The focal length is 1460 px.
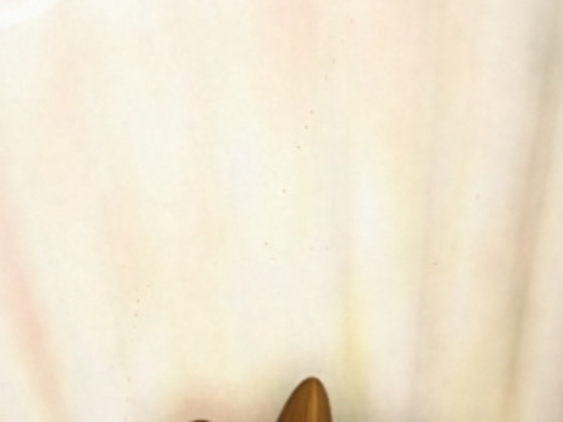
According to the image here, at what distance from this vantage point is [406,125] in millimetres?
160

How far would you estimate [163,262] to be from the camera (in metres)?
0.168

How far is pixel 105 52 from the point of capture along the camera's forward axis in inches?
5.88

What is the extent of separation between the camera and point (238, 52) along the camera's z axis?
154mm

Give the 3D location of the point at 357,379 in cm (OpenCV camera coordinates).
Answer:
(1.0, 2.1, 18.4)

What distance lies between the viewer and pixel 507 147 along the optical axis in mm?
157

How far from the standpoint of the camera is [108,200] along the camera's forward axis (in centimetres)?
16.0

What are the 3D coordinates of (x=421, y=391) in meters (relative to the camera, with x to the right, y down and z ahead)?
(0.018, 0.023, 0.183)

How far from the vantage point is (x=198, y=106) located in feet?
0.518

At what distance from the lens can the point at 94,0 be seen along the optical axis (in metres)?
0.145

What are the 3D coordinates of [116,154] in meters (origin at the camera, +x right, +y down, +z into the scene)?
(-0.018, -0.006, 0.157)

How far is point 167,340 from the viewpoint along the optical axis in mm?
176
